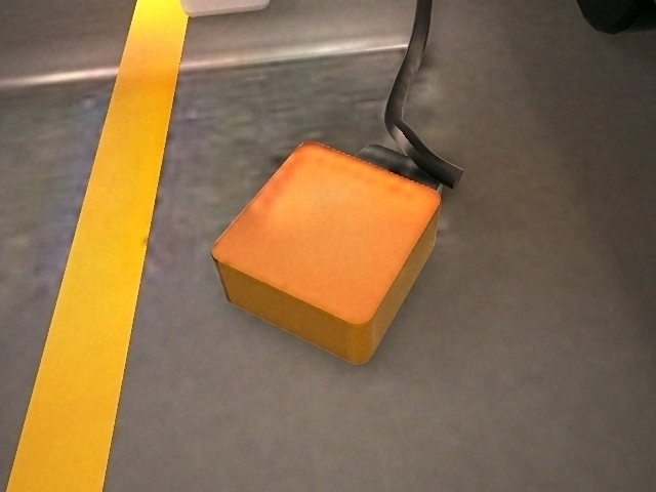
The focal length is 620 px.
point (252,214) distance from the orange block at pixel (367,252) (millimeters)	61
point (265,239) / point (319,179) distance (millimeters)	45
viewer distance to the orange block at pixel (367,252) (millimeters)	289
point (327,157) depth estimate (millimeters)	326
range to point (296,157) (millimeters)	326
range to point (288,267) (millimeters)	286
